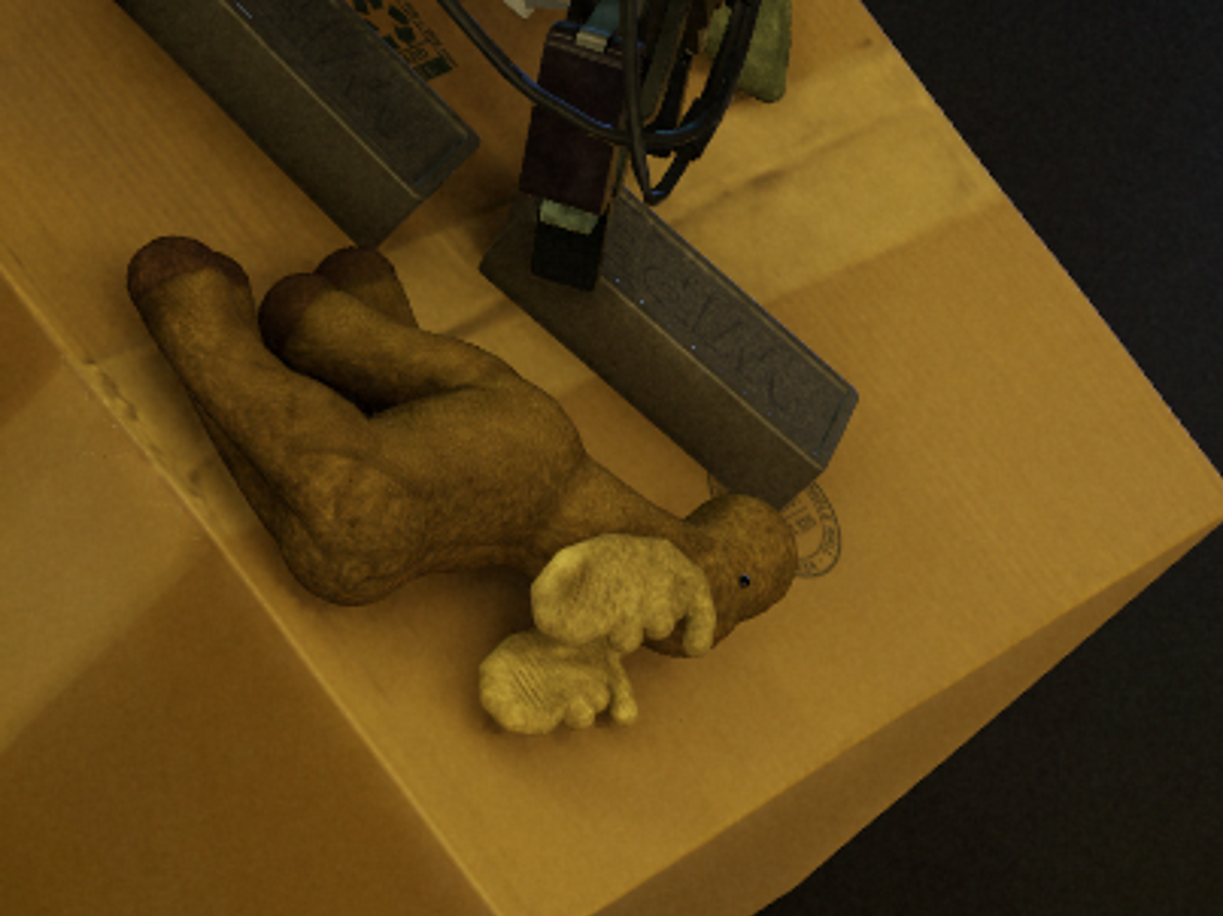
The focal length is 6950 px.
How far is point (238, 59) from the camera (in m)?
2.150
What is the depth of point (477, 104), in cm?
224.8
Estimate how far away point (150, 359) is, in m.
2.066
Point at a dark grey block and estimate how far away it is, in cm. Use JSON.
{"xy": [326, 104], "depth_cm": 214.6}
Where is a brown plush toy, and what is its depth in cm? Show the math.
Position in the image: (338, 474)
Edges: (127, 288), (700, 658)
Apparent span = √((700 - 127)² + (658 - 288)²) = 682 px
True span ≈ 20.2 cm
Depth = focal length · true span / apparent span = 6950 · 20.2 / 682 = 205.9 cm
